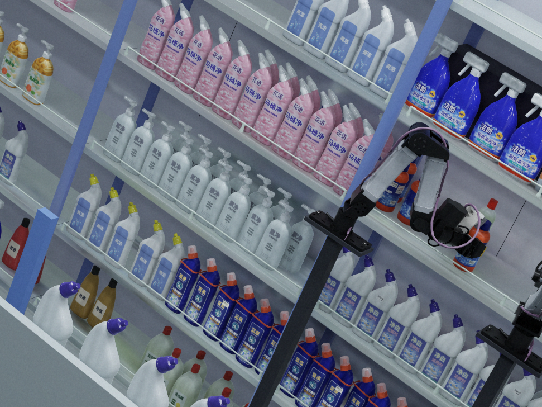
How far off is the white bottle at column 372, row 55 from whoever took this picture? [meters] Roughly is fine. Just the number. 3.9
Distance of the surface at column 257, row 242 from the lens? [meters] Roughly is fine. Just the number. 4.3
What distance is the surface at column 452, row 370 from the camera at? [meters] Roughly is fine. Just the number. 4.0
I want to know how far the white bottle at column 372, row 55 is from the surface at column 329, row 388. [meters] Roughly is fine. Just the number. 1.1
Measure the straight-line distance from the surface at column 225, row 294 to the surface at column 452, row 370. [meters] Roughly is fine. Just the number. 0.8
